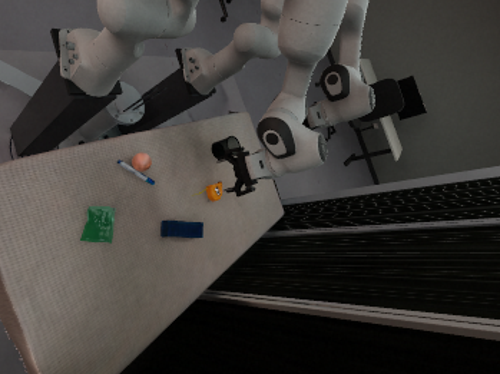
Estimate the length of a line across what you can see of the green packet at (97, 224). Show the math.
True size ≈ 9.5 cm
Edge pixels: (96, 241), (99, 206)
Size in the image = √((99 − 96)² + (241 − 206)²) = 35 px
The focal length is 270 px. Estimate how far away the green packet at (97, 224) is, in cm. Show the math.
Depth = focal length × true size ÷ size in the image = 270 × 9.5 ÷ 35 = 73.3 cm
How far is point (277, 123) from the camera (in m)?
0.628
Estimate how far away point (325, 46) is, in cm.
50.5
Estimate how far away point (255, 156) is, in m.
0.704
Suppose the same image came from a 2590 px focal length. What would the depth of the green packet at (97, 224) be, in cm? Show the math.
Depth = focal length × true size ÷ size in the image = 2590 × 9.5 ÷ 35 = 703.0 cm
